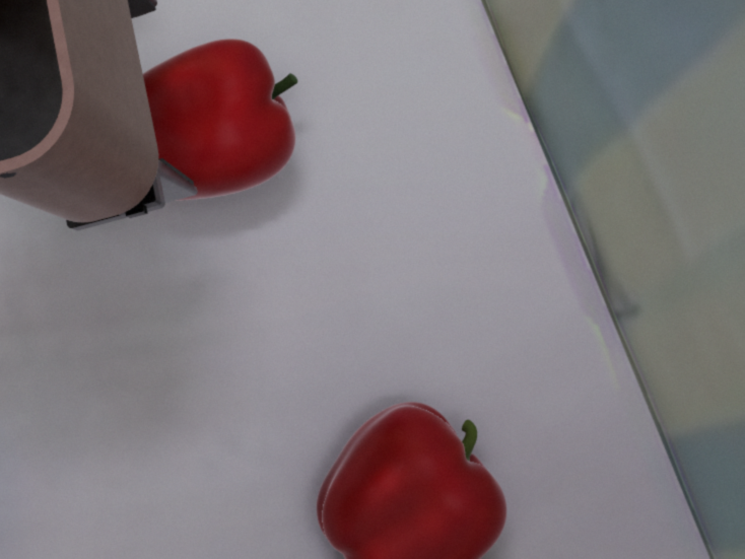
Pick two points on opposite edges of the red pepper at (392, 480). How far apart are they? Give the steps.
Physical size ≈ 8.2 cm
Edge pixels: (324, 480), (496, 480)
Size in the image = 496 − 324 = 172 px
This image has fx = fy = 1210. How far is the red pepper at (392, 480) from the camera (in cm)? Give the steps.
Depth = focal length × physical size / size in the image = 1210 × 8.2 / 172 = 57.7 cm
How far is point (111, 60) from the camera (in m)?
0.408
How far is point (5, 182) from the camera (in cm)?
36.6
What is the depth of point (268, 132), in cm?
58.5
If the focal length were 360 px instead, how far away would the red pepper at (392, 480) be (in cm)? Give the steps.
Depth = focal length × physical size / size in the image = 360 × 8.2 / 172 = 17.2 cm
